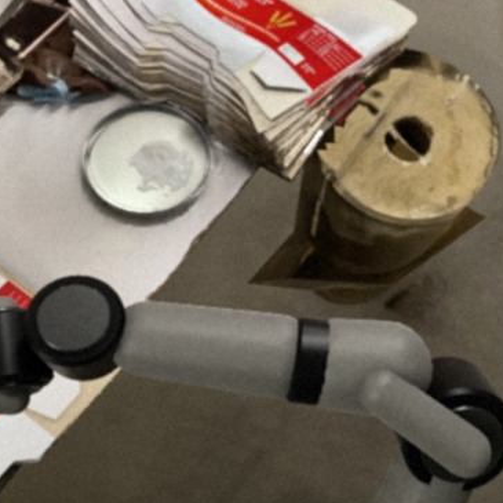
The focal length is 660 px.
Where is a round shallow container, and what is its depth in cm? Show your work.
Pixel: (124, 145)
Opposite edges: (81, 159), (210, 159)
Apparent size = 210 - 81 = 129 px
True size ≈ 14.8 cm
Depth = focal length × true size / apparent size = 660 × 14.8 / 129 = 75.7 cm
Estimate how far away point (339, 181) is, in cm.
120.2
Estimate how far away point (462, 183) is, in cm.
122.9
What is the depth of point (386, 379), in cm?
45.5
